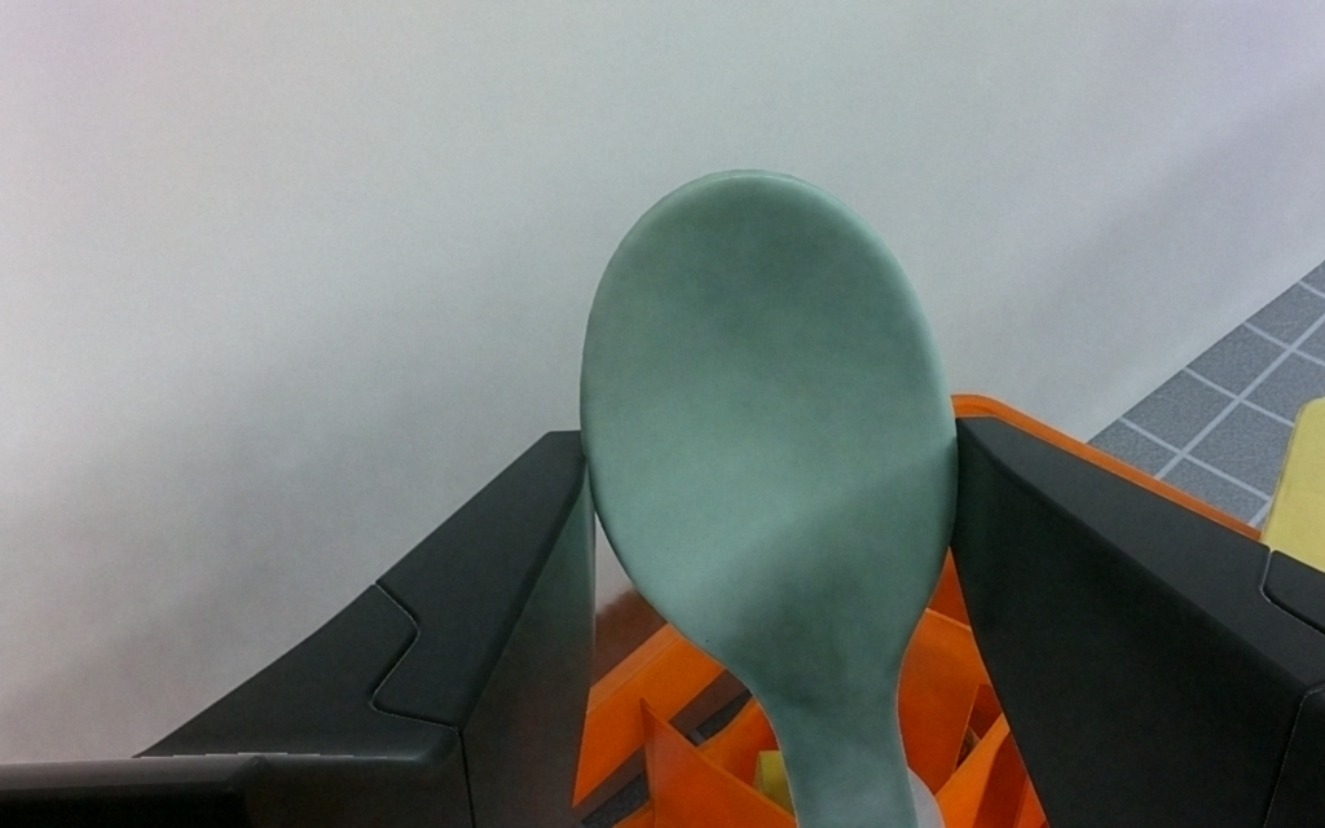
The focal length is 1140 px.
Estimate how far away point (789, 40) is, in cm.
24.8
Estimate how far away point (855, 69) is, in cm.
26.6
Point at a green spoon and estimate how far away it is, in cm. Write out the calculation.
Location: (756, 529)
Endpoints: (591, 498), (957, 498)
Apparent size = 957 − 591 = 366 px
Actual size ≈ 3.4 cm
Distance from the camera = focal length × actual size ÷ apparent size = 1140 × 3.4 ÷ 366 = 10.6 cm
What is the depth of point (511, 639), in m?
0.07
